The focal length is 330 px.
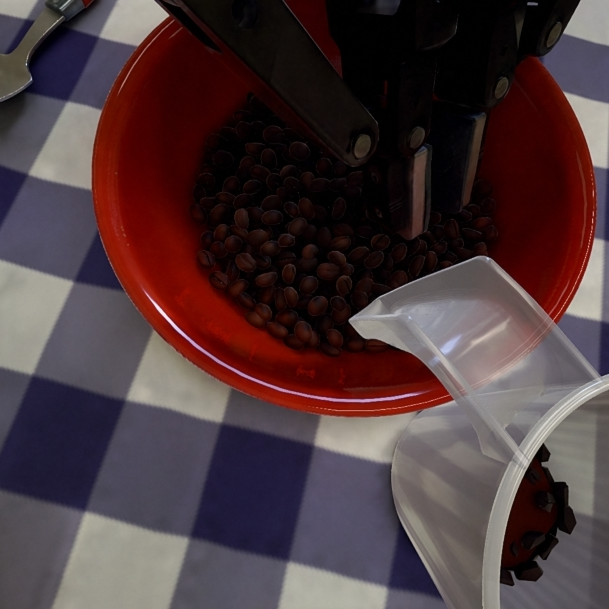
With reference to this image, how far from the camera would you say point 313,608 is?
0.419 ft

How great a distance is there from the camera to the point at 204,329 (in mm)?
102

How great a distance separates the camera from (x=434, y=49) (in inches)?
3.06

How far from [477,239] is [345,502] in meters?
0.121

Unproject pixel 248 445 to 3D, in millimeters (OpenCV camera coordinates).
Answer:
(-23, 58, 139)

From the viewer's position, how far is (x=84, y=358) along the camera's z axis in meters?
0.143

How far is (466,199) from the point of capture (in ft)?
0.420

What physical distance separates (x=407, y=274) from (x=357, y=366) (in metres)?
0.046

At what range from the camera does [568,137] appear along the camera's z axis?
11.6cm

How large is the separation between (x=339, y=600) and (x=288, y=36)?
0.177 m

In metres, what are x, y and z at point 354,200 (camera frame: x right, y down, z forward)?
(0.023, -0.047, 0.152)

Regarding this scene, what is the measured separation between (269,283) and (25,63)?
0.567 feet

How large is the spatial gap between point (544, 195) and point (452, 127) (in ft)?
0.148

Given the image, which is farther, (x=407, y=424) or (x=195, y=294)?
(x=407, y=424)

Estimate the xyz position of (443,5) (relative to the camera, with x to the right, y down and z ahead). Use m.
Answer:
(0.028, -0.061, 0.068)

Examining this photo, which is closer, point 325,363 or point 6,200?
point 325,363

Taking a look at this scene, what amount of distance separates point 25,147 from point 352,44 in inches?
6.58

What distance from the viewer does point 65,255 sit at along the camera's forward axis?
0.499 ft

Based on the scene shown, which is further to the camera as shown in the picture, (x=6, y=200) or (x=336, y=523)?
(x=6, y=200)

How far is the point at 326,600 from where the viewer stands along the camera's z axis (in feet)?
0.422

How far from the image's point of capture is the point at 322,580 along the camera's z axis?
0.426 ft
